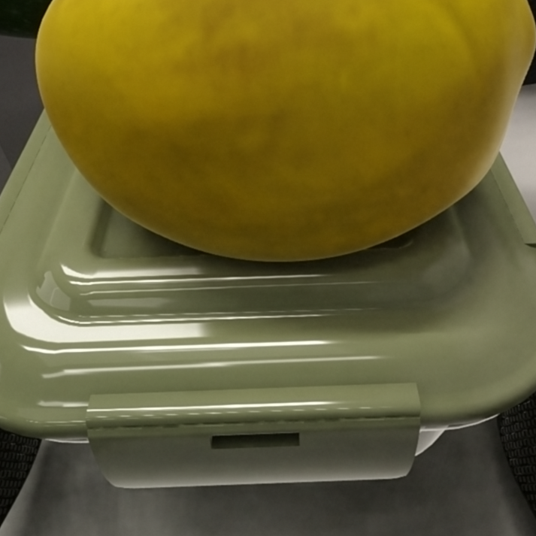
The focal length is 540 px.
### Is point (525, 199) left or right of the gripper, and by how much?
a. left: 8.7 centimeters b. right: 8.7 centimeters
b.

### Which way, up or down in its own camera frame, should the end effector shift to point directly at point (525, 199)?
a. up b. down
a.

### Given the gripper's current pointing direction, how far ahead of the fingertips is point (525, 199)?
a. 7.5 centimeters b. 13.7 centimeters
a.

